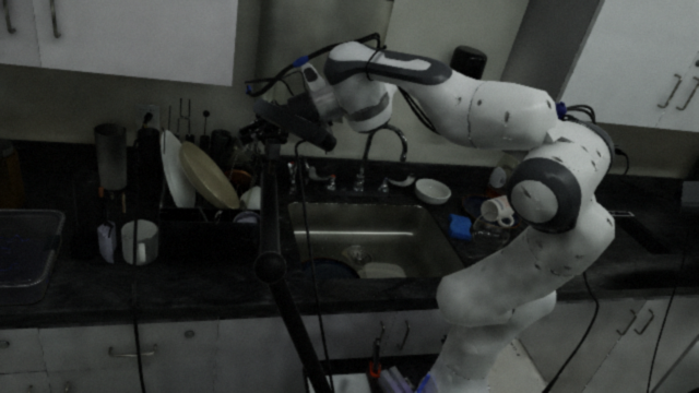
Let me know whether the cream plate @ (204, 180) is farther from the camera than 2 metres. True or false?
Answer: false
Let me know whether the point at (128, 107) is farther from the camera than 3.3 metres. True or false?
Answer: false
Let me know whether the point at (692, 85) is farther from the camera than 1.2 metres. True or false?
Answer: true
Let me know whether the point at (624, 190) is farther from the camera than 4 metres. True or false?
Answer: false
